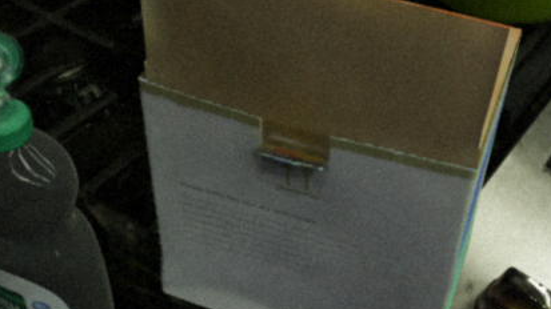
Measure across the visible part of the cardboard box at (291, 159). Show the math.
Physical size ≈ 15.8 cm
Edge pixels: (144, 123), (477, 206)
Apparent size = sqrt((477 - 144)^2 + (206 - 123)^2) = 343 px
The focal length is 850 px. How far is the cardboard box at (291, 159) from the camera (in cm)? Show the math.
Distance from the camera = focal length * physical size / apparent size = 850 * 15.8 / 343 = 39.2 cm
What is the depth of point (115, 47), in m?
0.79
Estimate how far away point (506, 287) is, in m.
0.50
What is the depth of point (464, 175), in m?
0.34
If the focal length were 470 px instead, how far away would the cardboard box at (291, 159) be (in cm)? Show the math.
Distance from the camera = focal length * physical size / apparent size = 470 * 15.8 / 343 = 21.7 cm
